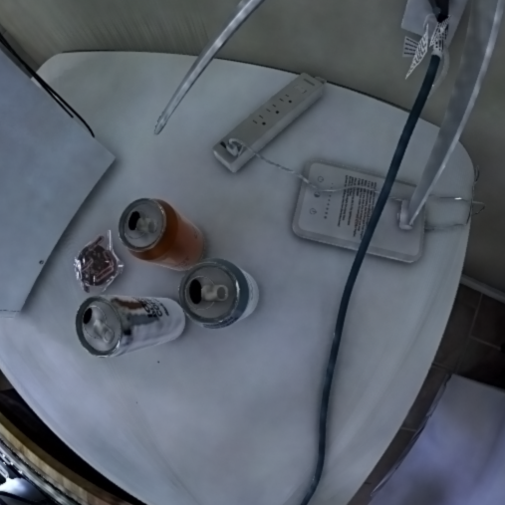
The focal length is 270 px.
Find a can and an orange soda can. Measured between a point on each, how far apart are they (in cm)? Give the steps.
Can: at (217, 282), depth: about 22.6 cm
Orange soda can: at (142, 223), depth: about 25.2 cm
Difference across the image: about 9.1 cm
Depth difference = 25.2 - 22.6 = 2.6 cm
Distance = sqrt(difference across the image^2 + depth difference^2) = sqrt(9.1^2 + 2.6^2) = 9.5 cm
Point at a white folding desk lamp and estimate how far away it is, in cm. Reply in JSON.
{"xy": [402, 240], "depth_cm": 30.4}
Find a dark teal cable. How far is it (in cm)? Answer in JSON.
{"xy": [430, 74], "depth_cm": 17.2}
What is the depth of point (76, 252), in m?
0.392
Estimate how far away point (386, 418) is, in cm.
25.3
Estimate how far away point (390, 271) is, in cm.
31.2
